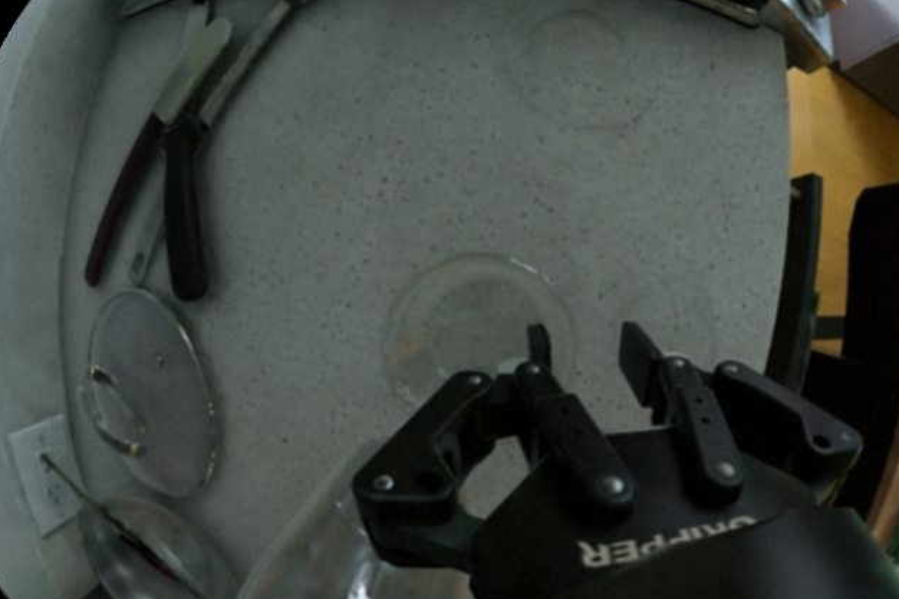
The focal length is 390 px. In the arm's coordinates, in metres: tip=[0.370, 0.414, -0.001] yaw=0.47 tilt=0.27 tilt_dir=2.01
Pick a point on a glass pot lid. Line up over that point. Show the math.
Glass pot lid: pixel (158, 425)
Going straight down, the gripper lands at: (563, 327)
Error right in the picture ≈ -0.288 m
Error up in the picture ≈ -0.066 m
Picture right, in the arm's axes = (cos(yaw), sin(yaw)) = (cos(0.47), sin(0.47)) = (0.892, 0.453)
Picture up, in the arm's axes = (-sin(yaw), cos(yaw)) = (-0.453, 0.892)
Move = error right × picture right + error up × picture up = -0.288 × (0.892, 0.453) + (-0.066) × (-0.453, 0.892) = (-0.227, -0.189) m
Goal = tip + move = (0.370, 0.414) + (-0.227, -0.189) = (0.143, 0.225) m
Distance to move = √((-0.227)² + (-0.189)²) = 0.295 m
Lined up before moving (within 0.02 m)? 0.295 ≥ 0.02, so no
